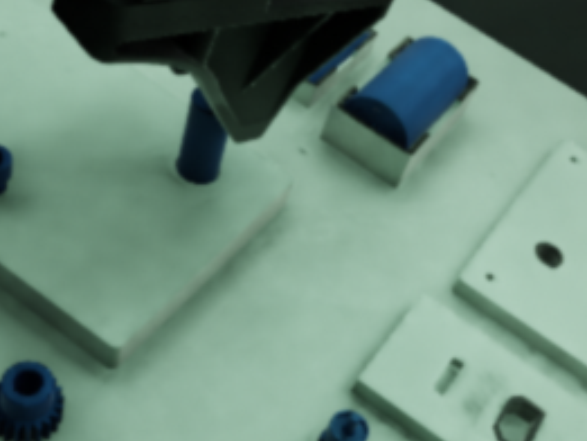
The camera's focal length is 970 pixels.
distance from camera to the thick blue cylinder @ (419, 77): 40.3cm.
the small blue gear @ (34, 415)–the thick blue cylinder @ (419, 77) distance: 20.8cm.
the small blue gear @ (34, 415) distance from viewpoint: 29.0cm.
